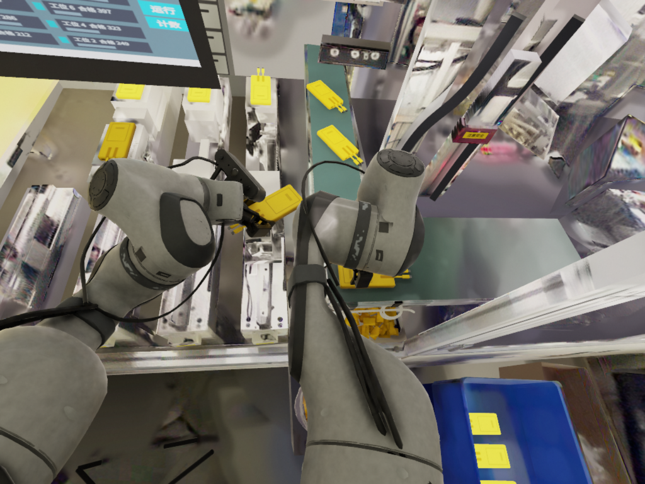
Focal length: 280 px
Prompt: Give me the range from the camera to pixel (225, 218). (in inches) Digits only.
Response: 18.5

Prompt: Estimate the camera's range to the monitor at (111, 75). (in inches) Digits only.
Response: 28.7

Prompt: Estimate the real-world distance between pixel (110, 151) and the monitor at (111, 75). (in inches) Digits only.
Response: 7.6

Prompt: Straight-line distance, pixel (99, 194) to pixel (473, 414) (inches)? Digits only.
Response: 51.5

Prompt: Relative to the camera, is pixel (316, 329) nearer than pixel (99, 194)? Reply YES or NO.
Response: YES

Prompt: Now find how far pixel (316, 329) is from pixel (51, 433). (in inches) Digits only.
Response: 7.7

